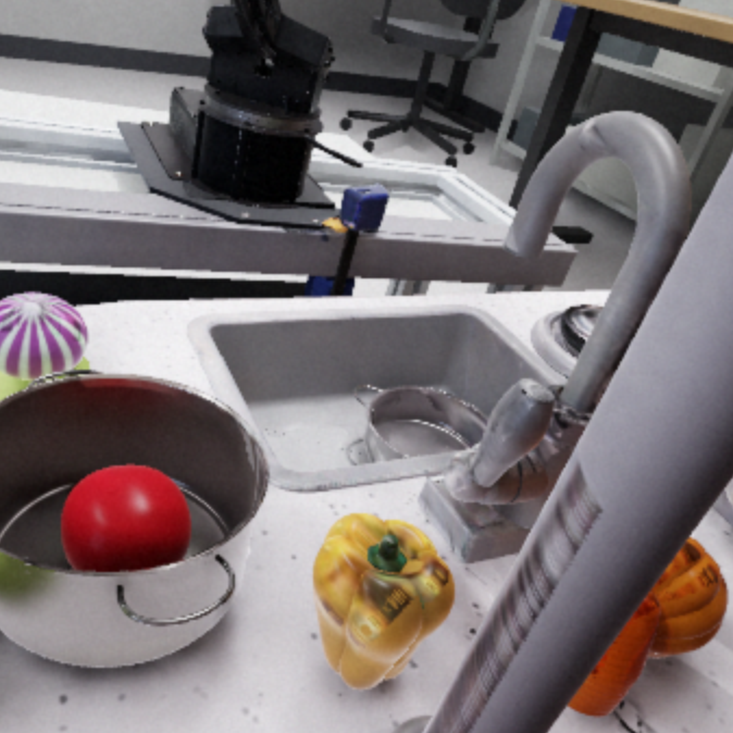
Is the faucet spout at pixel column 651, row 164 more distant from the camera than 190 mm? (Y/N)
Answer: Y
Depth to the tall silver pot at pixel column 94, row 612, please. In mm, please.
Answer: 210 mm
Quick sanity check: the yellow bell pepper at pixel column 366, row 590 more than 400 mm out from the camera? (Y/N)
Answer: N
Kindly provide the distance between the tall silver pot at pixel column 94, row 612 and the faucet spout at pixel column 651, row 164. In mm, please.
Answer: 260 mm
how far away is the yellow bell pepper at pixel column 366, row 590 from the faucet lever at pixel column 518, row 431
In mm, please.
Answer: 96 mm
